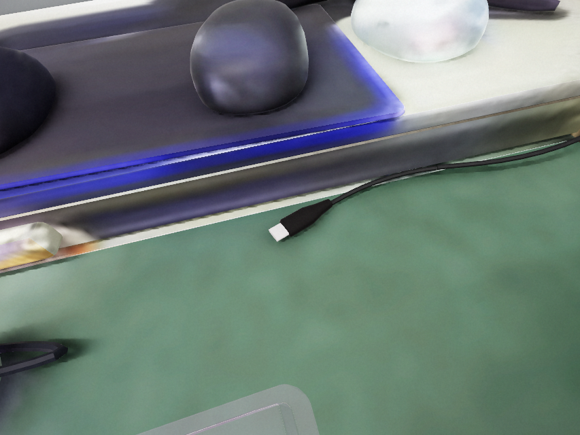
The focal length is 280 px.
the point at (315, 28) to the point at (481, 406) depth separation: 5 inches
the black cable plug at (295, 226) camera range: 5 inches
viewer distance to the black mouse at (266, 71): 5 inches
closest to lens, the point at (405, 396) or the point at (137, 300): The point at (405, 396)
Euclidean distance the point at (481, 406) to the black cable plug at (295, 226): 4 inches
